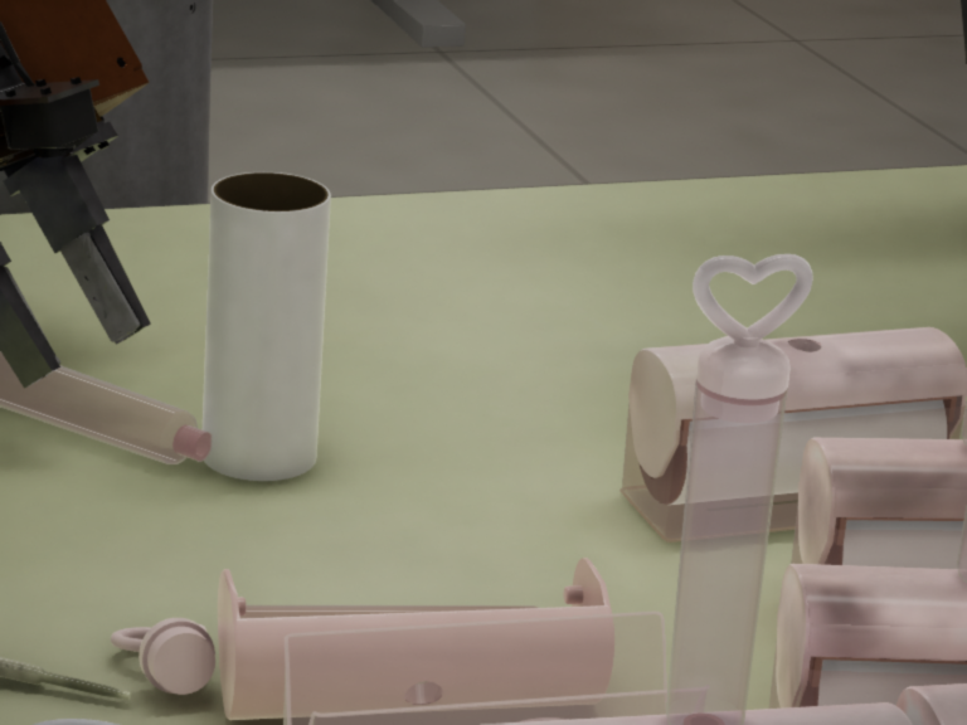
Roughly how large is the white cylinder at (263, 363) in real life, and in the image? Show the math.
Physical span: about 10.8 cm
Edges: (259, 480), (271, 172)
Span in the image = sqrt((271 - 259)^2 + (480 - 172)^2) = 308 px
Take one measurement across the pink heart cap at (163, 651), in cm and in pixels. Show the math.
Physical span: about 2.1 cm
Edges: (157, 623), (173, 693)
Span in the image = sqrt((173 - 157)^2 + (693 - 623)^2) = 72 px
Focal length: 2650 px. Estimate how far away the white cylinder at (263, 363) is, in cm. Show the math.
Distance = focal length * physical span / span in the image = 2650 * 10.8 / 308 = 92.9 cm
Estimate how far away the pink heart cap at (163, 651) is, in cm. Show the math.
Distance = focal length * physical span / span in the image = 2650 * 2.1 / 72 = 77.3 cm
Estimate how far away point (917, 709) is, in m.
0.703
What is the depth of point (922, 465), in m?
0.836
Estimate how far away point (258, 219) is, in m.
0.887
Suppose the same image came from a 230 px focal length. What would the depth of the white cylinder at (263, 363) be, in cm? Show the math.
Distance = focal length * physical span / span in the image = 230 * 10.8 / 308 = 8.1 cm
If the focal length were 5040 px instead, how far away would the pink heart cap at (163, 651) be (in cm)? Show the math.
Distance = focal length * physical span / span in the image = 5040 * 2.1 / 72 = 147.0 cm
